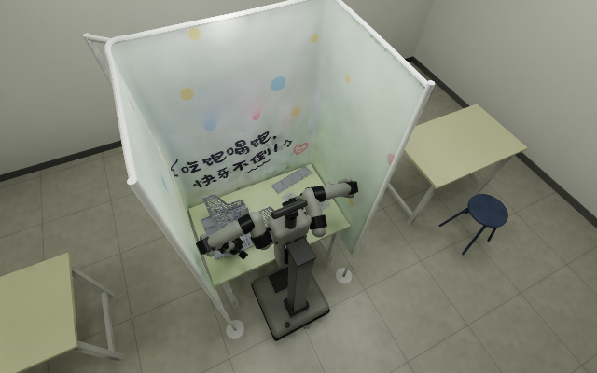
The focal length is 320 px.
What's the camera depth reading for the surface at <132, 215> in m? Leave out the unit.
3.01

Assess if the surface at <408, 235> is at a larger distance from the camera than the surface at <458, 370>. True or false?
true

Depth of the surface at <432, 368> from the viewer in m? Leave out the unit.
2.36

